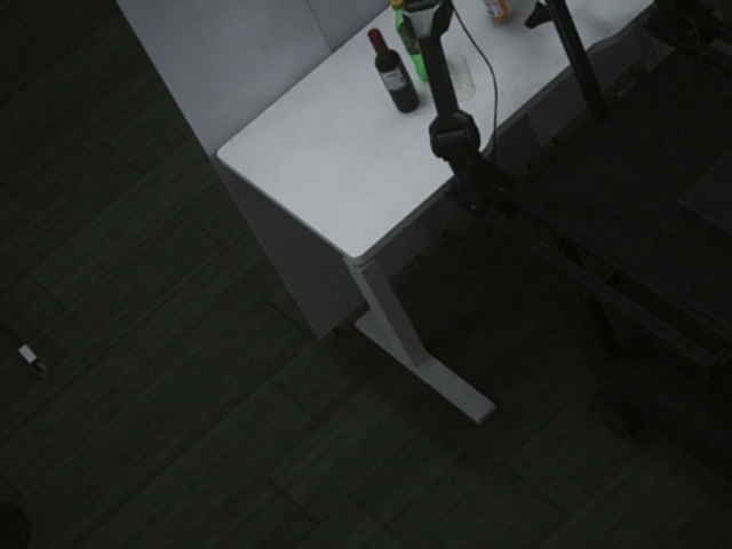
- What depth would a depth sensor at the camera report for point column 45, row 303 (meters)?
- Approx. 5.97 m.
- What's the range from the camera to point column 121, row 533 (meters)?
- Approx. 5.28 m.
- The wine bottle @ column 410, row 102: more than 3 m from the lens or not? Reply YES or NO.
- YES.
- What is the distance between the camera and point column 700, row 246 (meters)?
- Approx. 4.18 m.
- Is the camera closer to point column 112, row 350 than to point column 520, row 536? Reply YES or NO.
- NO.
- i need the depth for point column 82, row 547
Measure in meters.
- Approx. 5.30 m.
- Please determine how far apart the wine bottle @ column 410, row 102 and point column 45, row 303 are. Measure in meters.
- Approx. 1.68 m.
